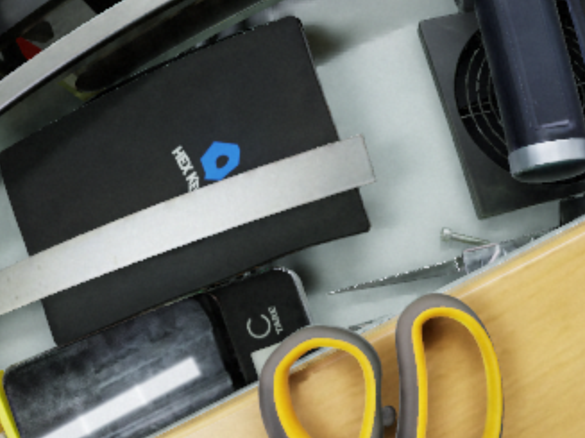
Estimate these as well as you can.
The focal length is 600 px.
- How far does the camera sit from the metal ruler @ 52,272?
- The camera is 335 mm from the metal ruler @ 52,272.
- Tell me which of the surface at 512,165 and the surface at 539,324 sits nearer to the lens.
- Pretty sure it's the surface at 539,324.
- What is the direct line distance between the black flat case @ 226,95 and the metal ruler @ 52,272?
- Straight line: 143 mm.
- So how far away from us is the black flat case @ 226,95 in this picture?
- The depth is 320 mm.
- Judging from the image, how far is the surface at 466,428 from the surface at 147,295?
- I get 204 mm.
